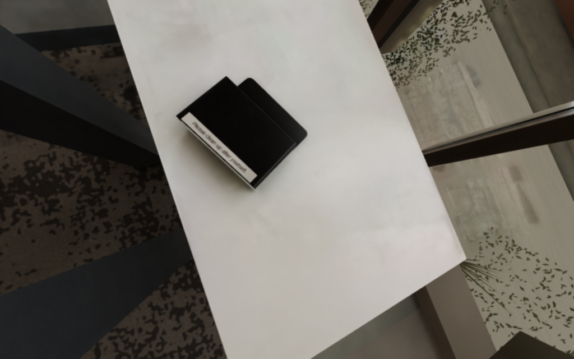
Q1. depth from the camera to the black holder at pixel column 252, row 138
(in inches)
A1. The camera sees the black holder at pixel column 252, row 138 at a depth of 8.2 inches.

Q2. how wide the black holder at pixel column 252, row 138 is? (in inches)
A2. The span of the black holder at pixel column 252, row 138 from edge to edge is 4.9 inches.

